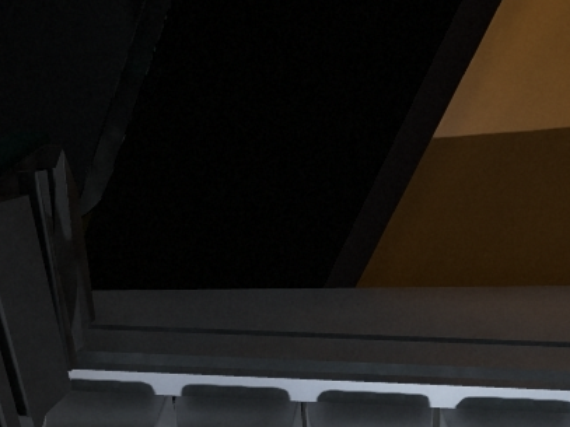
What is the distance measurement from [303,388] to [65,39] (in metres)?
0.436

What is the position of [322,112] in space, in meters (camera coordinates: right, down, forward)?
(0.050, -0.129, 0.893)

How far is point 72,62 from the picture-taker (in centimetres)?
49.0

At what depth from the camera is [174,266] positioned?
1.028m

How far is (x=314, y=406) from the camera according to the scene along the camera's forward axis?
9.9 cm

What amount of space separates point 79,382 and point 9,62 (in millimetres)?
439

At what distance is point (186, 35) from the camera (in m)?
0.865

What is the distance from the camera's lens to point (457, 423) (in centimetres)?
9.5

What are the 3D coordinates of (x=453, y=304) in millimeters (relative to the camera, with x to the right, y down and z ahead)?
(27, 14, 107)

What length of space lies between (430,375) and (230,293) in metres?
0.037

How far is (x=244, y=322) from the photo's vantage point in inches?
4.19

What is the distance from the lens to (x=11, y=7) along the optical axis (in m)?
0.477

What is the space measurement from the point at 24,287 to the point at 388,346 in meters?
0.052

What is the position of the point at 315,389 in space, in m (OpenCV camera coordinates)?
(0.004, 0.025, 0.098)

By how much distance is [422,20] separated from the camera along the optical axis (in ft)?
2.706

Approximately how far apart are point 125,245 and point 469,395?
3.146ft

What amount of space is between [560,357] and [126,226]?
94.5 centimetres

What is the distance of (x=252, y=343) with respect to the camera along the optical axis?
103mm
